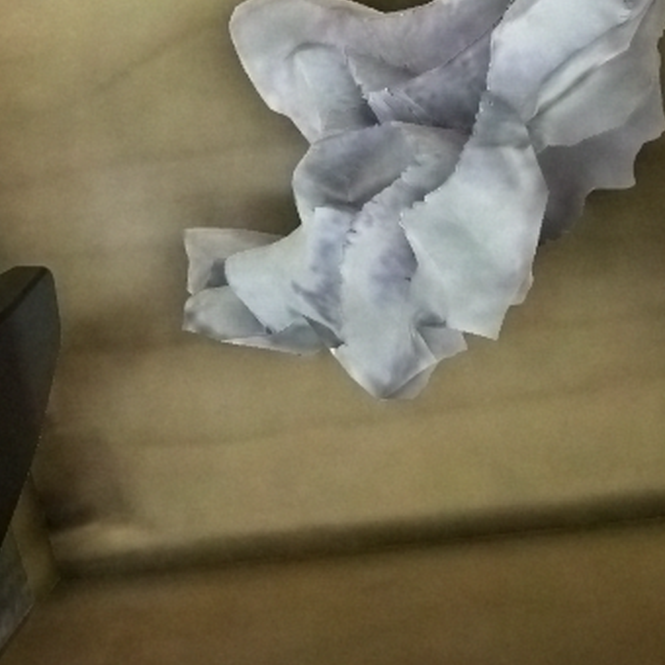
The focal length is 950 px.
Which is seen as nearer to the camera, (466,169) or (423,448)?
(466,169)

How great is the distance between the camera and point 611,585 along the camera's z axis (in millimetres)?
174

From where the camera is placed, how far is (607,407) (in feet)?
0.615

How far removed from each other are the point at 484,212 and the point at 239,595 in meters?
0.110

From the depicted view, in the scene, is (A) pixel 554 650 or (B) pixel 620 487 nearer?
(A) pixel 554 650

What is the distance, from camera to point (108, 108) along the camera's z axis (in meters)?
0.182

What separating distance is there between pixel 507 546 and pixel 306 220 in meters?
0.095

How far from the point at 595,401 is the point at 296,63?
0.289 ft

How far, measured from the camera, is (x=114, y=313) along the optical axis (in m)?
0.195

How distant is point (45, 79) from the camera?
182mm

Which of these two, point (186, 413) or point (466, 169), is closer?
point (466, 169)

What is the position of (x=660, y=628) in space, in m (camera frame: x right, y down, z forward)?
(0.053, 0.048, 0.160)

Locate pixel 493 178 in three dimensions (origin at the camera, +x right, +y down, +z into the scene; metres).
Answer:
(0.020, -0.019, 0.116)

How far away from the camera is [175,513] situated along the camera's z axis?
20.7 centimetres

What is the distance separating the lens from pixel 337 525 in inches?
7.97

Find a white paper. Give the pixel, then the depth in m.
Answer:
[448, 116], 0.134 m

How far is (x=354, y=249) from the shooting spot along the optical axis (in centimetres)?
12.5

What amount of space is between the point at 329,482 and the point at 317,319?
6.8cm
